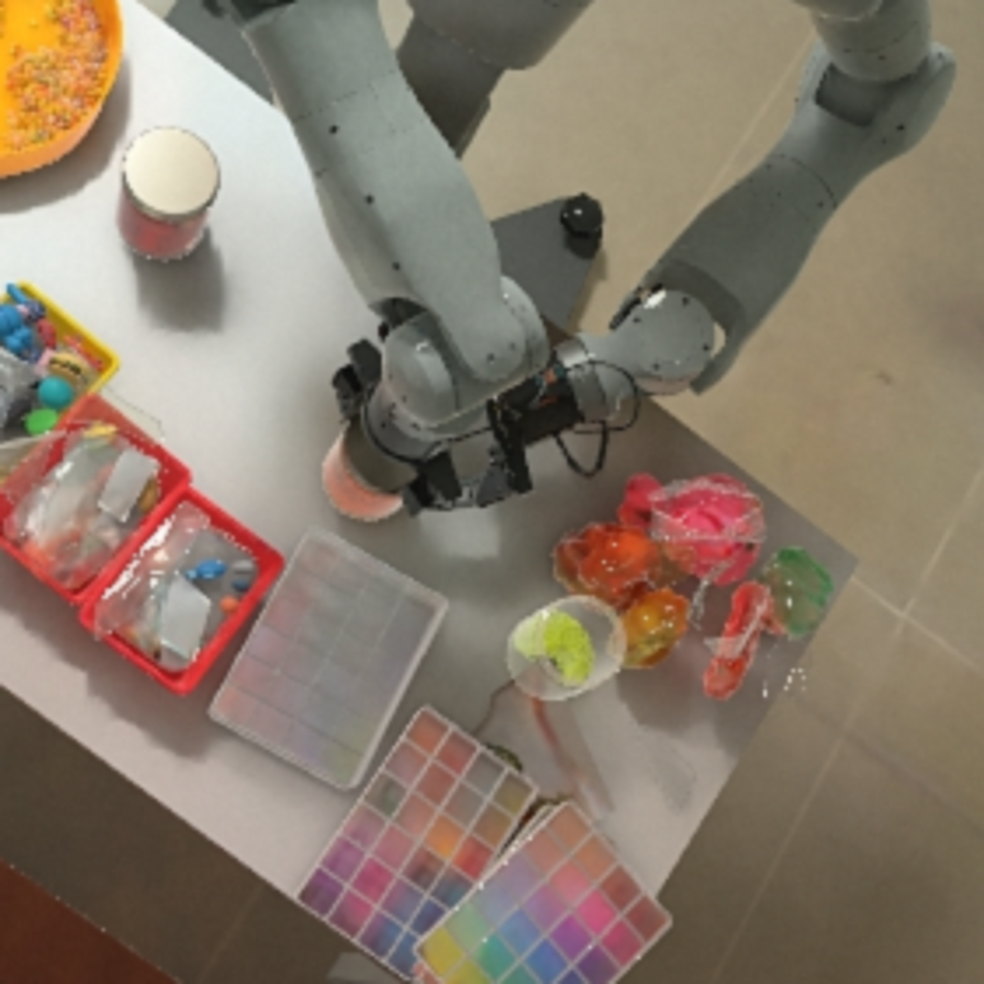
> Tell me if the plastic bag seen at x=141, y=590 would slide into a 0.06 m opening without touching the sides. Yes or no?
No.
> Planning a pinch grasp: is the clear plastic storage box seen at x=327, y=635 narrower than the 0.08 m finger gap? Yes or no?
No.
